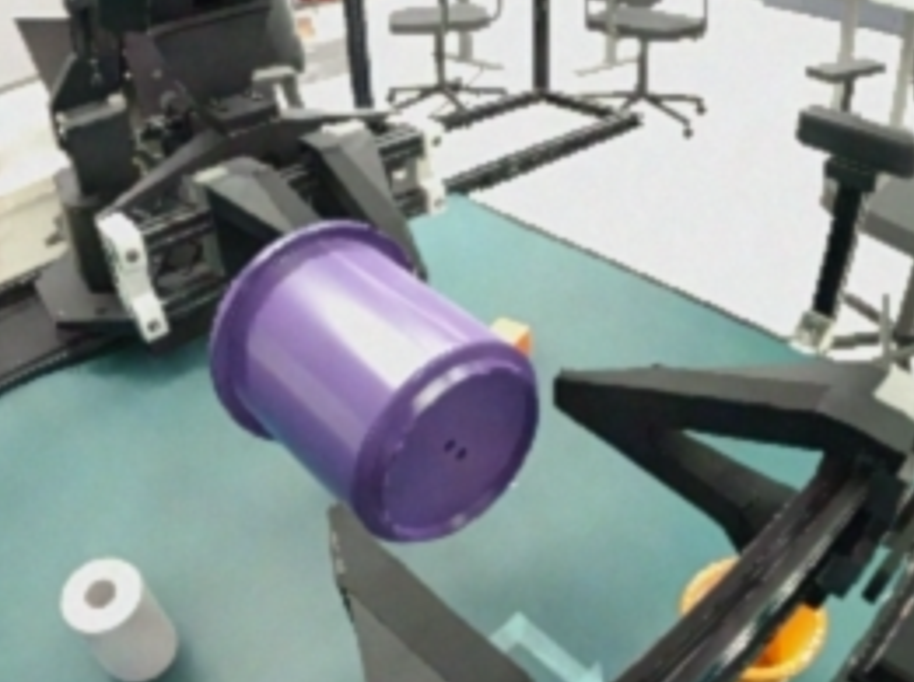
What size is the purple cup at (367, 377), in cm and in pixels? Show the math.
True size ≈ 9.6 cm
Edge pixels: (242, 269), (504, 495)
Size in the image = √((504 − 242)² + (495 − 269)²) = 346 px
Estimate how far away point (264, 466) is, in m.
0.412
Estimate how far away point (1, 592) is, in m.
0.310
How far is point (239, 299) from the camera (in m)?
0.189
